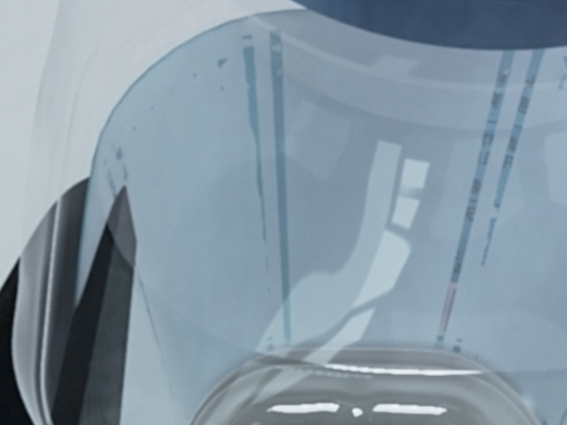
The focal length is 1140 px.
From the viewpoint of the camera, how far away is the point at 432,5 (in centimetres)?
4.8

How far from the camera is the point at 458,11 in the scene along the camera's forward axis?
48 mm

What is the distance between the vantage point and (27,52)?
26.3cm

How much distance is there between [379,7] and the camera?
0.05 meters
